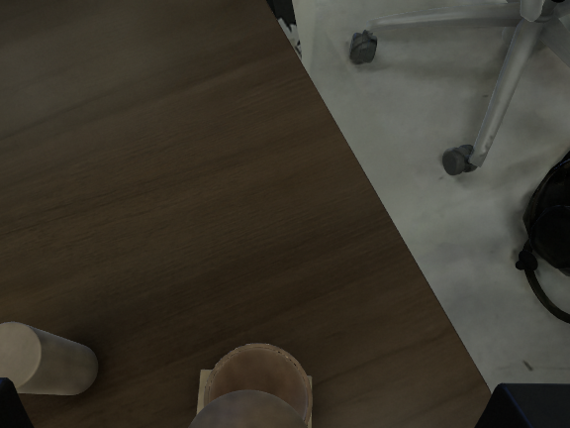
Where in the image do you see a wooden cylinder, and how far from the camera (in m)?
(9, 343), 0.210 m

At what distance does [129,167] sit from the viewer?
1.114ft

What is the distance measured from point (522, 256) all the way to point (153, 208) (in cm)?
89.3

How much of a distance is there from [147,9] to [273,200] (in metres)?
0.19

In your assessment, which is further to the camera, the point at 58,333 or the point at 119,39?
the point at 119,39

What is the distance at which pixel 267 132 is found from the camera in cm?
35.7

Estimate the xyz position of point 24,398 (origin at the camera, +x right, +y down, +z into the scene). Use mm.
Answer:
(-152, 108, 284)

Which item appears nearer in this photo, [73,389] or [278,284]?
[73,389]

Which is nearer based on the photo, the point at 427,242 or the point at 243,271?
the point at 243,271

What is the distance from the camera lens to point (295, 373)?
22.9 centimetres

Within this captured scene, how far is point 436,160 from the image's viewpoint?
3.821ft

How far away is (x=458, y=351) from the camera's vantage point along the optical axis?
0.32m

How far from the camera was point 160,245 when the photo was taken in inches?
12.70

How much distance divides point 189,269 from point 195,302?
0.02m

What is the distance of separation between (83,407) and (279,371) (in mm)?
131

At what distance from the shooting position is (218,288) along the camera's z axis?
0.32 metres

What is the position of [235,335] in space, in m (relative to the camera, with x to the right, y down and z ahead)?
(-0.031, 0.074, 0.307)

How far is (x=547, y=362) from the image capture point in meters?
1.02
